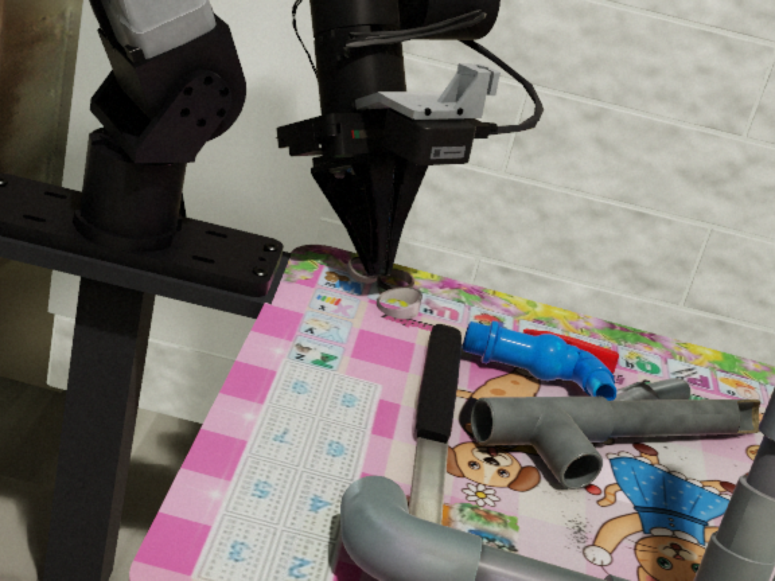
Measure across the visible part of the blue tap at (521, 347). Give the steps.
True span ≈ 9.2 cm
Edges: (466, 330), (613, 376)
Apparent span = √((613 − 466)² + (376 − 330)²) = 154 px
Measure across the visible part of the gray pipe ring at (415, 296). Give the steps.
True span ≈ 2.9 cm
Edges: (376, 303), (421, 303)
Apparent span = 421 − 376 = 45 px
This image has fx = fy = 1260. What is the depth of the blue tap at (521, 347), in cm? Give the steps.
Depth = focal length × true span ÷ apparent span = 1260 × 9.2 ÷ 154 = 75.3 cm
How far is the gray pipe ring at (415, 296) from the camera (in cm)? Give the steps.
Depth = focal length × true span ÷ apparent span = 1260 × 2.9 ÷ 45 = 81.2 cm
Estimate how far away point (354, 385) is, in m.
0.728
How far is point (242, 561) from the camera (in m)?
0.572
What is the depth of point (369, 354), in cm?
76.3
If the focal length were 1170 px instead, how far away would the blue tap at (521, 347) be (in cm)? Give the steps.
Depth = focal length × true span ÷ apparent span = 1170 × 9.2 ÷ 154 = 69.9 cm
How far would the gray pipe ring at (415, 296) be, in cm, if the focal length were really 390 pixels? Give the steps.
Depth = focal length × true span ÷ apparent span = 390 × 2.9 ÷ 45 = 25.1 cm
